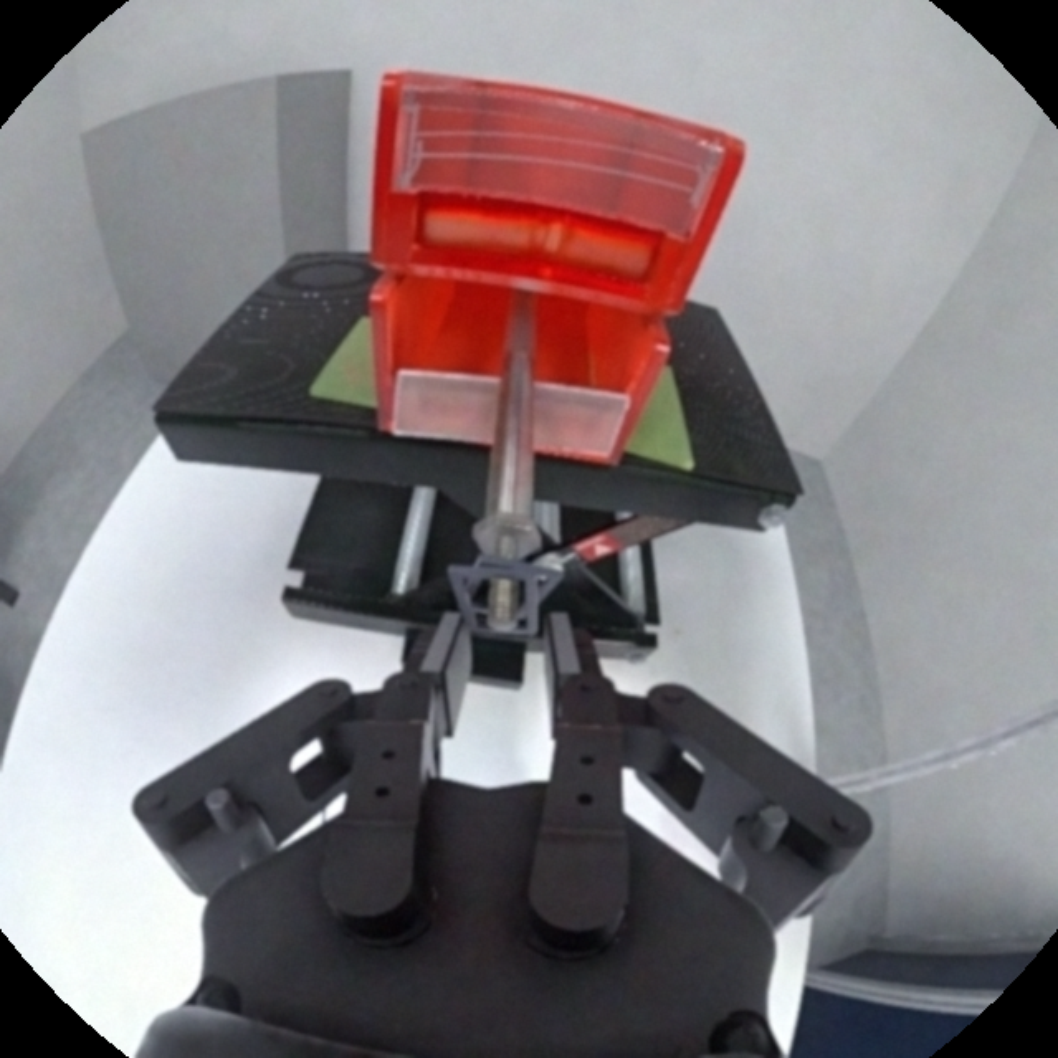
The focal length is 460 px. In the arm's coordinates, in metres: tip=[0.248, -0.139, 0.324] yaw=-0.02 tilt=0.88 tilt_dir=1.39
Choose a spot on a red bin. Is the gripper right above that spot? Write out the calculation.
Red bin: at (633, 192)
Spot straight below the gripper: (462, 750)
Gap right in the image ≈ 0.020 m
Gap up in the image ≈ 0.099 m
Image right, in the arm's axes = (cos(yaw), sin(yaw)) = (cos(-0.02), sin(-0.02)) = (1.000, -0.020)
Image up, in the arm's axes = (-sin(yaw), cos(yaw)) = (0.020, 1.000)
Move = gap right × image right + gap up × image up = 0.020 × (1.000, -0.020) + 0.099 × (0.020, 1.000) = (0.022, 0.099) m
New position = tip + move = (0.248, -0.139) + (0.022, 0.099) = (0.270, -0.040) m
Distance to move = √(0.022² + 0.099²) = 0.101 m
Lined up (within 0.02 m)? 0.101 ≥ 0.02, so no
